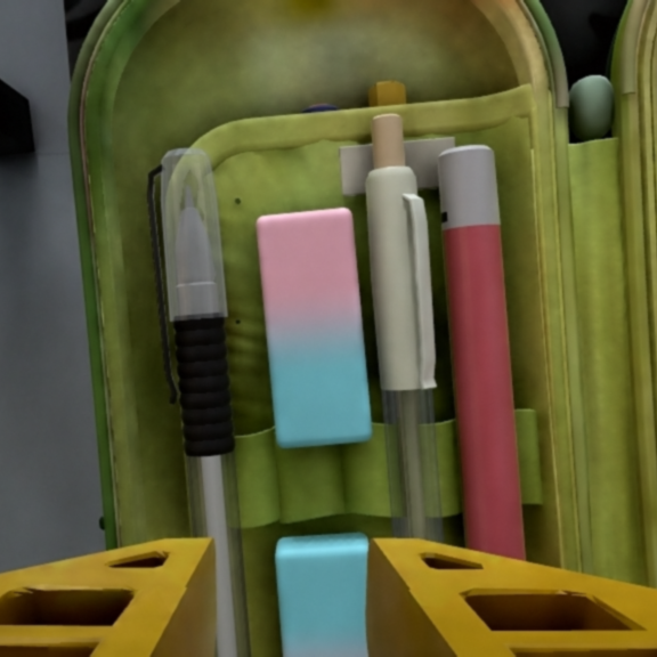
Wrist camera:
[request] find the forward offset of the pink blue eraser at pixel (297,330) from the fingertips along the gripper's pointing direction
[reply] About 70 millimetres
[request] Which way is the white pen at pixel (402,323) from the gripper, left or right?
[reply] Right
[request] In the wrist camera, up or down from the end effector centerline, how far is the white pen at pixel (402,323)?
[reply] Up: 8 millimetres
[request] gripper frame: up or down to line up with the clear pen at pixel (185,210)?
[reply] Up
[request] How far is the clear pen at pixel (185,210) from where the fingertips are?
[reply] About 86 millimetres
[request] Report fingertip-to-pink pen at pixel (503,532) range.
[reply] About 77 millimetres
